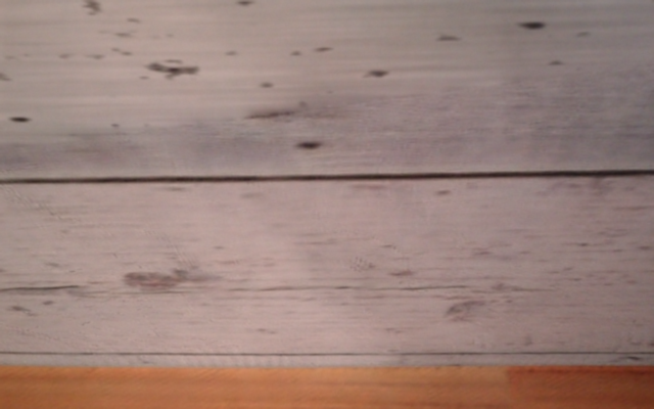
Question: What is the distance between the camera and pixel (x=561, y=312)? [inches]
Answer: 7.2in

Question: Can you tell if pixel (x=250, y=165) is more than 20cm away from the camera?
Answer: No

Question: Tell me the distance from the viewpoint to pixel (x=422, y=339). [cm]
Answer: 20.4cm

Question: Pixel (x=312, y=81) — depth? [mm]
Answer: 100mm

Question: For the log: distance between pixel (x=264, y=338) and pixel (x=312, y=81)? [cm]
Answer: 11.9cm

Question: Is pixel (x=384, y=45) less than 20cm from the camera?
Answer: Yes

